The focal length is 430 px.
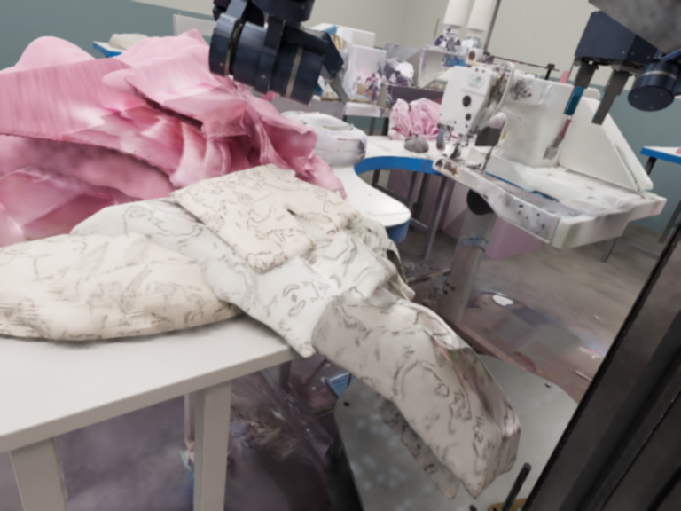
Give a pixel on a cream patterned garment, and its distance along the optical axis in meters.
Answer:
(242, 202), 0.522 meters

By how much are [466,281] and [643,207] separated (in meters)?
0.775

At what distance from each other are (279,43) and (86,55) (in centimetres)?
34.6

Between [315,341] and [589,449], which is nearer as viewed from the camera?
[315,341]

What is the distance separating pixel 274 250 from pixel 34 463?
28.3cm

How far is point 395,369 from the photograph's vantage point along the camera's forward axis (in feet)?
1.445

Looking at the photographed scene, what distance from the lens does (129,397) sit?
364mm

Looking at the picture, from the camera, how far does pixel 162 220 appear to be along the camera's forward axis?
0.480 meters

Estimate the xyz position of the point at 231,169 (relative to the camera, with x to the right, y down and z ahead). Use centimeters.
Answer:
(-16.7, -13.3, 65.7)

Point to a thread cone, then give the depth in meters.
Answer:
(474, 29), 1.234 meters

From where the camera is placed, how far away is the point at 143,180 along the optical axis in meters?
0.573

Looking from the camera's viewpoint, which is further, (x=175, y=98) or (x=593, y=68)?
(x=593, y=68)

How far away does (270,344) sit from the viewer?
0.452 m

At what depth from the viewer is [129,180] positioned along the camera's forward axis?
575 mm

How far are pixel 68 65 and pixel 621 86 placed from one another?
0.839 m

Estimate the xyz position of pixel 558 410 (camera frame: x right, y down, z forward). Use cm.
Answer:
(45.2, 32.1, 88.9)

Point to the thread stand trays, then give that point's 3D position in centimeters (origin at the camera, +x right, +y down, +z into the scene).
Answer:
(450, 44), at (30.0, -57.3, 116.4)

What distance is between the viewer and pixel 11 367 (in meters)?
0.370

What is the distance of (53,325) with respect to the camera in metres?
0.389

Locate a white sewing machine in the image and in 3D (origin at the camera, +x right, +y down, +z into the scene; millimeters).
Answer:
(571,150), at (598, -272, 1108)
